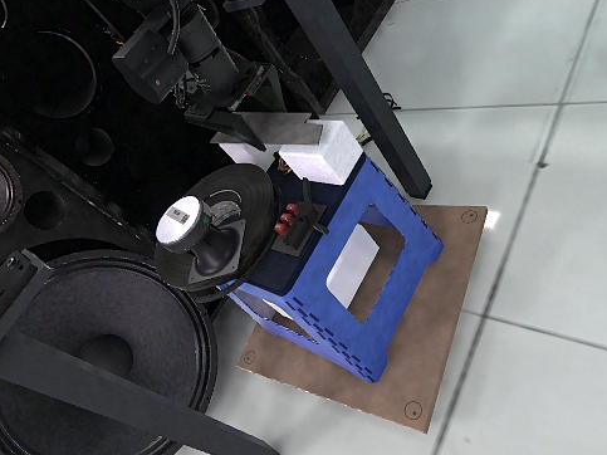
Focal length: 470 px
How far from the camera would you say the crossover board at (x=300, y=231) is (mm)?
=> 637 mm.
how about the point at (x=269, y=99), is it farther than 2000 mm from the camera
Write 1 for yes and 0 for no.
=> 0
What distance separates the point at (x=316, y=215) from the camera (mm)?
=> 651 mm.
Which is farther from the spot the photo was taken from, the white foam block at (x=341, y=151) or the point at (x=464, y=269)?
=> The point at (x=464, y=269).
